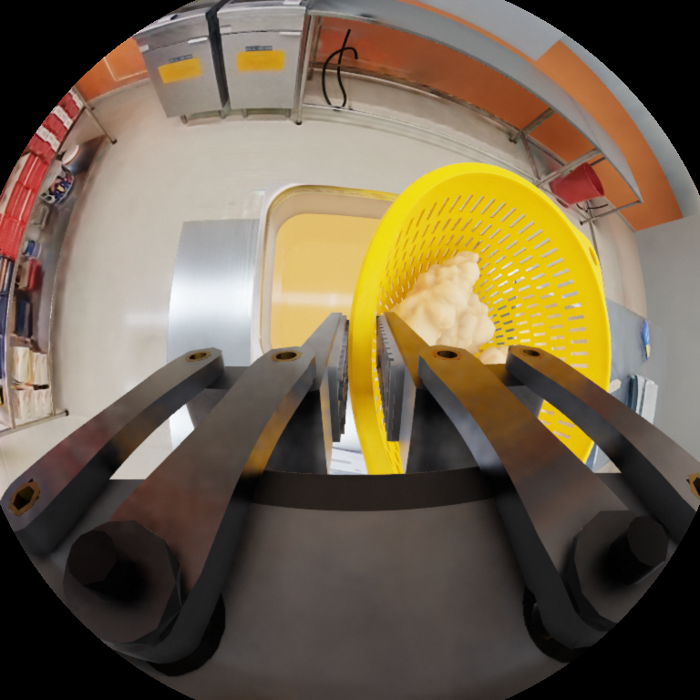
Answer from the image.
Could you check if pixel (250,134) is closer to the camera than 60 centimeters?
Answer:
No.
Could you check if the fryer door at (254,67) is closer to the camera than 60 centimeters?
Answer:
No.
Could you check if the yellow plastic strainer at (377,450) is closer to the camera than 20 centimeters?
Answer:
Yes.
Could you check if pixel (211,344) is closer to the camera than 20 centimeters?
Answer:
No.
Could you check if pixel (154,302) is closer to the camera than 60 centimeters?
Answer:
No.
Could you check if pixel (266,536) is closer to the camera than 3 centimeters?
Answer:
Yes.
